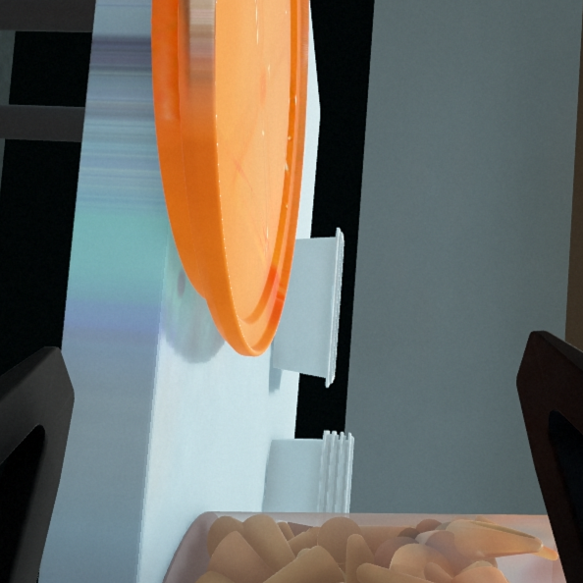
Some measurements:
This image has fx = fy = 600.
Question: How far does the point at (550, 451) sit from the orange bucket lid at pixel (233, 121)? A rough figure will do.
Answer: 5 inches

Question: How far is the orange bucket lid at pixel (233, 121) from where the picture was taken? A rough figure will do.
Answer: 7 inches

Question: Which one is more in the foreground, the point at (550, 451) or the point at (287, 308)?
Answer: the point at (550, 451)

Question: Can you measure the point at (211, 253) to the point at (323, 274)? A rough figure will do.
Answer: 10 inches

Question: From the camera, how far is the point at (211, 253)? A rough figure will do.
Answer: 6 inches

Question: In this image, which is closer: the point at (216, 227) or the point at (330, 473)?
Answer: the point at (216, 227)

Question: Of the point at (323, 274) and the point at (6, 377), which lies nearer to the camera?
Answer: the point at (6, 377)

